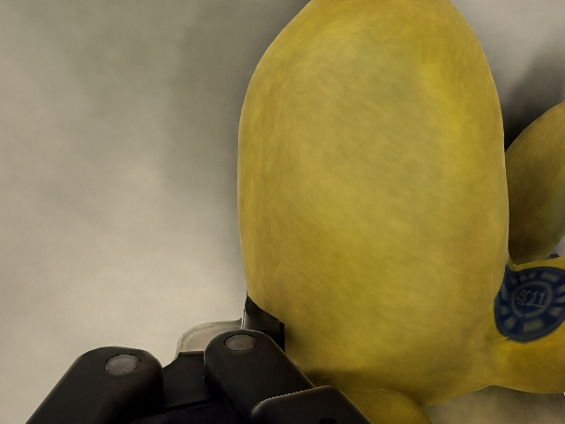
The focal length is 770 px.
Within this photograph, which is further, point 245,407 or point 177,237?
point 177,237

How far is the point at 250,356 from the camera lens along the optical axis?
120 millimetres

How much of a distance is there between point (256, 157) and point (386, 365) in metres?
0.041

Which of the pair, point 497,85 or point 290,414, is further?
point 497,85

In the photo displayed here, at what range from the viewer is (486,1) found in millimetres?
160

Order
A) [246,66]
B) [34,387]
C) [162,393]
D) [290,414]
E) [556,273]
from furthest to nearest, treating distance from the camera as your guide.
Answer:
[34,387] > [246,66] > [556,273] > [162,393] > [290,414]

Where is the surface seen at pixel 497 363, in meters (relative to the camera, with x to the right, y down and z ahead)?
(0.037, 0.026, 0.133)

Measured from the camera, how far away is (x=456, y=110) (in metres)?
0.120

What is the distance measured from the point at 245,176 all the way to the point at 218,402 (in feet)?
0.129

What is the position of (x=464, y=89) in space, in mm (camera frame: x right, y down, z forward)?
(28, -19, 121)

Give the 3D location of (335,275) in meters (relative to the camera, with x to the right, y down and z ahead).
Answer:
(0.008, 0.010, 0.124)

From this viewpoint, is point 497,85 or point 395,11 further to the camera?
point 497,85

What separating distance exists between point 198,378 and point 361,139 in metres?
0.046

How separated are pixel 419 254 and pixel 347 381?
0.030 m

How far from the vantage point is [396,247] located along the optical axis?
0.119 meters

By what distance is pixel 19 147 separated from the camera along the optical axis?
17.2 centimetres

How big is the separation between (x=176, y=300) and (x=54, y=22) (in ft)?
0.228

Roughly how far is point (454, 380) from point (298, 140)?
0.162 feet

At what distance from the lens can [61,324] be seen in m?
0.188

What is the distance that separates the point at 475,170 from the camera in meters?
0.122

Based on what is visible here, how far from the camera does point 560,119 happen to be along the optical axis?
0.504ft

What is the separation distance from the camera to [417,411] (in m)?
0.131

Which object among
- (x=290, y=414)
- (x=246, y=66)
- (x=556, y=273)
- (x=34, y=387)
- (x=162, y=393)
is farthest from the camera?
(x=34, y=387)
